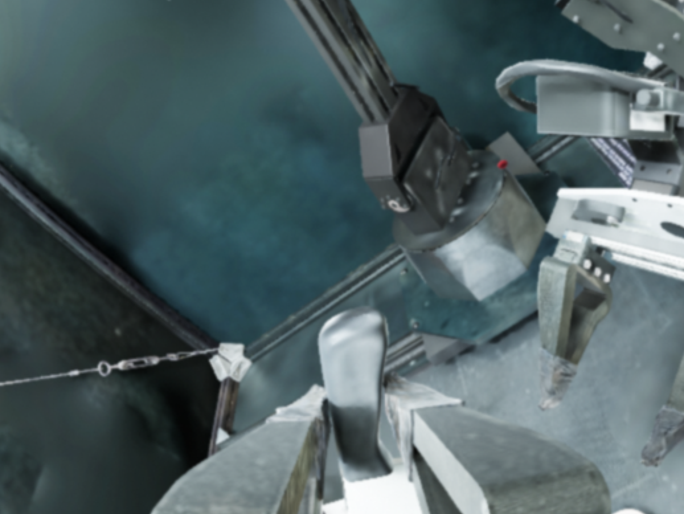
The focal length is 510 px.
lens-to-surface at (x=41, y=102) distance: 20.8 inches
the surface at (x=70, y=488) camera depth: 17.7 inches
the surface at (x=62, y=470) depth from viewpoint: 17.9 inches
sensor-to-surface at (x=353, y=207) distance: 26.9 inches
